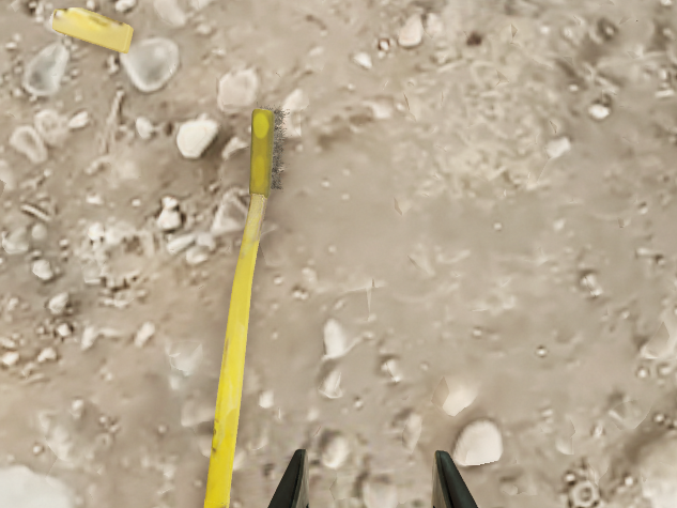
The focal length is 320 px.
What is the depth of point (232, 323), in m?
0.168
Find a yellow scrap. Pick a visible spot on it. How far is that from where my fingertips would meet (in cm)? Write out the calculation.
Where the fingertips would meet: pixel (368, 468), depth ~ 9.9 cm
Yellow scrap: pixel (81, 24), depth ~ 18.9 cm
Ahead = object depth - fingertip depth = 18.9 - 9.9 = 9.0 cm
Right of the fingertips ~ -16.8 cm
Down from the fingertips ~ -18.9 cm
Total distance = sqrt(ahead**2 + right**2 + down**2) = sqrt(9.0**2 + (-16.8)**2 + (-18.9)**2) = 26.8 cm
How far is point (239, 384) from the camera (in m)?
0.171
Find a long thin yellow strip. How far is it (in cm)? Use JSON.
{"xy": [233, 378], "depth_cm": 17.1}
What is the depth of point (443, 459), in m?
0.094
